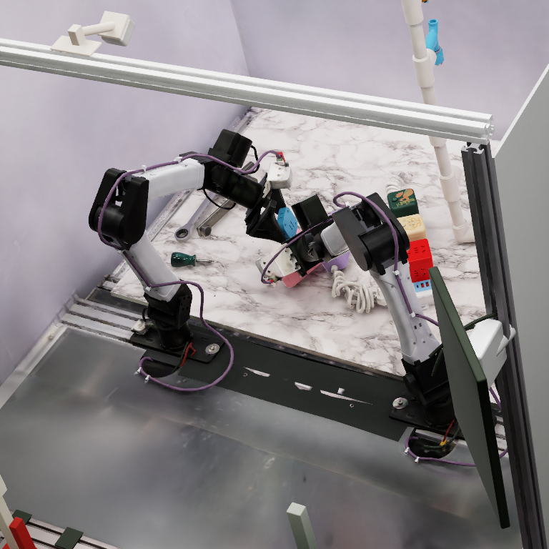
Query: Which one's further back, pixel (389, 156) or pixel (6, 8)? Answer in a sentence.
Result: When pixel (389, 156) and pixel (6, 8) are compared by camera distance, the farther is pixel (389, 156).
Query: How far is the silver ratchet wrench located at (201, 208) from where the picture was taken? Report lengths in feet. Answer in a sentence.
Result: The distance from the camera to the silver ratchet wrench located at (201, 208) comes out to 12.3 ft.
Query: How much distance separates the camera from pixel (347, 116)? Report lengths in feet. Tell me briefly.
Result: Pixel (347, 116) lies at roughly 7.6 ft from the camera.
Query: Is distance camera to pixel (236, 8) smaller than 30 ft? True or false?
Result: True.
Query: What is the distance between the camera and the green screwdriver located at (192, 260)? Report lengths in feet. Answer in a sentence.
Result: The distance from the camera to the green screwdriver located at (192, 260) comes out to 11.9 ft.
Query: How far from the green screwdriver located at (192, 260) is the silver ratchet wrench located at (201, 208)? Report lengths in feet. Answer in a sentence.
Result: The distance from the silver ratchet wrench located at (201, 208) to the green screwdriver located at (192, 260) is 0.6 ft.
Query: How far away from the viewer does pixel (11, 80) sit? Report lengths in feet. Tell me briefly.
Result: The distance from the camera to pixel (11, 80) is 10.9 ft.
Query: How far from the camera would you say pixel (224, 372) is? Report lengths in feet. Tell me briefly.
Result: Pixel (224, 372) appears at a camera distance of 11.0 ft.
